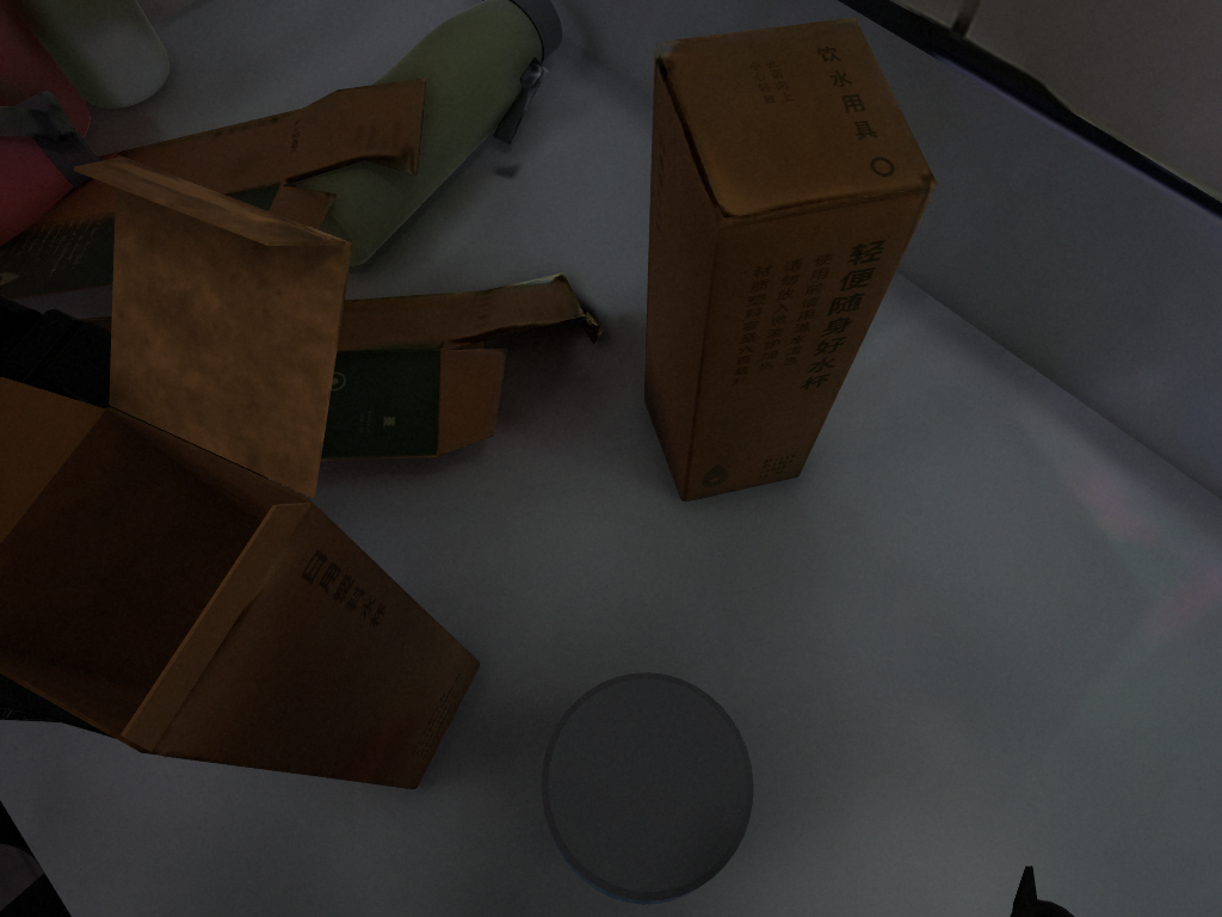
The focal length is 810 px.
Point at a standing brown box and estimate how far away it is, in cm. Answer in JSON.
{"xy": [764, 265], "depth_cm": 23.6}
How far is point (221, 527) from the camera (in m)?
0.252
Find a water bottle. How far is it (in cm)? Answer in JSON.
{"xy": [643, 736], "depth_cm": 17.0}
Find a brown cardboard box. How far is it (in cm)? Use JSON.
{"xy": [282, 669], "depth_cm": 19.9}
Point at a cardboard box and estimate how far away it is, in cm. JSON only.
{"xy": [403, 400], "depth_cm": 39.0}
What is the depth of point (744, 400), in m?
0.314
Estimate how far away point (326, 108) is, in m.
0.431
